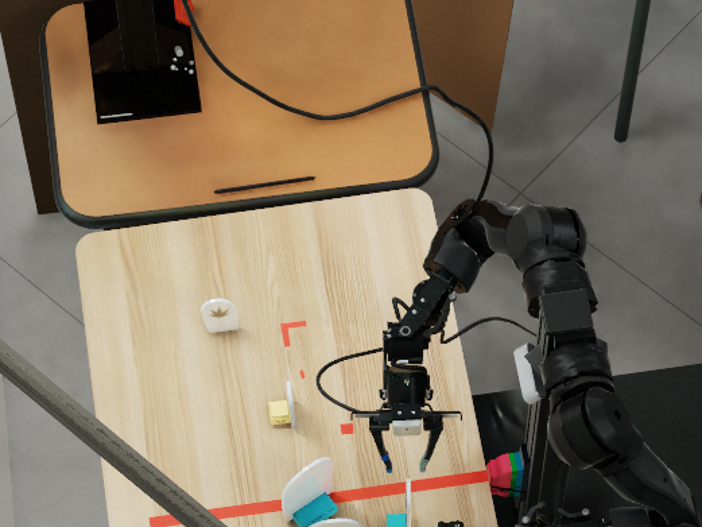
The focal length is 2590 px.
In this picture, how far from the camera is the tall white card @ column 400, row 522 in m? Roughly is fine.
4.0 metres.
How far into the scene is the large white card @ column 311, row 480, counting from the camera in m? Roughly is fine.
4.0 metres.
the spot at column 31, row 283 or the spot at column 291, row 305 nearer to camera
The spot at column 291, row 305.
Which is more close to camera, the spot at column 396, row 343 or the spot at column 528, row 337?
The spot at column 396, row 343.
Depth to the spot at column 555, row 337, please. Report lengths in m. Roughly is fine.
3.6 metres.
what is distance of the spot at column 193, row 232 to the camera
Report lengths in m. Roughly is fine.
4.3 metres.
